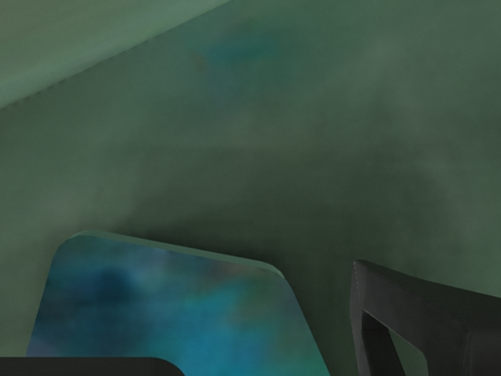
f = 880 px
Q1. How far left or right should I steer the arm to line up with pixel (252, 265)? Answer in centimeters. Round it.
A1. 2 cm right

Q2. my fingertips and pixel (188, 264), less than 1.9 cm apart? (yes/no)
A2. Yes

